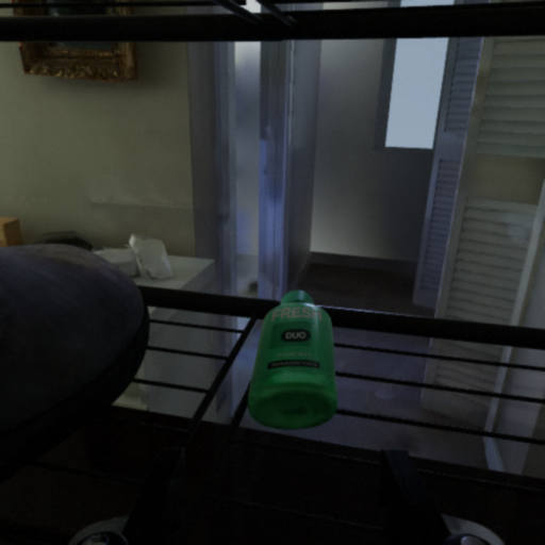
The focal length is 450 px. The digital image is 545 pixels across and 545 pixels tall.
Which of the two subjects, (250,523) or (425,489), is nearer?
(425,489)

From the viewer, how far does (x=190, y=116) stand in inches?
41.64

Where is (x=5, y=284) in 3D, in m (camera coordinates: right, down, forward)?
(-0.096, 0.004, 0.162)

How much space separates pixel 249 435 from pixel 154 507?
305 millimetres

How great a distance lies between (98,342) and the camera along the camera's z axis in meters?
0.19

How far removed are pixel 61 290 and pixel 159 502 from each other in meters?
0.11

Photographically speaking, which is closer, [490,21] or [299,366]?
[299,366]

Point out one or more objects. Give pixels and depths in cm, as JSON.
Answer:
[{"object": "black metal shoe rack", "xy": [382, 27], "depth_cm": 23.1}]

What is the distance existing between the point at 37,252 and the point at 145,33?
143 mm

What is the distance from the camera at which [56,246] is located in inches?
8.62

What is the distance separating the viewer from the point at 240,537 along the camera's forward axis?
1.003 ft

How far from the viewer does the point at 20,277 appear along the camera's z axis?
0.17m

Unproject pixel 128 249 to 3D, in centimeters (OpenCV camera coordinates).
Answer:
(-32.0, -5.1, 100.1)

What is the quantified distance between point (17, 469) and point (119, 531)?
86mm

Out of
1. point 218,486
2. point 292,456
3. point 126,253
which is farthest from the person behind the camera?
point 126,253

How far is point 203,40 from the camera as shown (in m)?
0.26

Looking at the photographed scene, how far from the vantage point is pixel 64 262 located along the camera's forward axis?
204mm

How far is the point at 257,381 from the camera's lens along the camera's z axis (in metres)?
0.20
